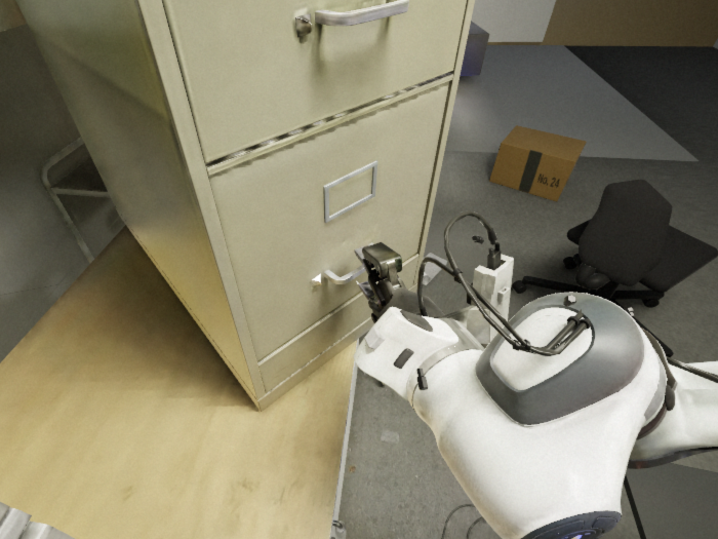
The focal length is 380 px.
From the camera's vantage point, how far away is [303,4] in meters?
0.295

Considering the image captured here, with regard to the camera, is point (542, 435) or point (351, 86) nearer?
point (542, 435)

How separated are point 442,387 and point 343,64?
1.013ft

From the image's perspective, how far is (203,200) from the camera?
1.071 ft

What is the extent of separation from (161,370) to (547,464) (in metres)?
0.616

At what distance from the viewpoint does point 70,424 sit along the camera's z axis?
1.893 ft

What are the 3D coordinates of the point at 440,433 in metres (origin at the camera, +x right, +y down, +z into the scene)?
(0.061, 0.129, 0.321)

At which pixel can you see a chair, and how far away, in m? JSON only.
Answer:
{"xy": [644, 243], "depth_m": 1.457}

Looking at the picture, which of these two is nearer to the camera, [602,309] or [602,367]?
[602,367]

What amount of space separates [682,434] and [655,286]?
4.743ft

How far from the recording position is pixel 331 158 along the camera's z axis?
16.55 inches

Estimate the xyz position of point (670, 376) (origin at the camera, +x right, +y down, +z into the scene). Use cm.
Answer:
(21.6, 7.4, 30.2)

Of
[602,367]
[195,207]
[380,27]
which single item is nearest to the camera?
[602,367]

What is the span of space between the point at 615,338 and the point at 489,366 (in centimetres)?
8.1

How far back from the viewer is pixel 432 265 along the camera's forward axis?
2.178 metres

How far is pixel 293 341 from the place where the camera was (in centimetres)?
56.9

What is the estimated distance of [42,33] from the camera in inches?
21.56

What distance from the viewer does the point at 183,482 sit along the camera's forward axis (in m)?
0.537
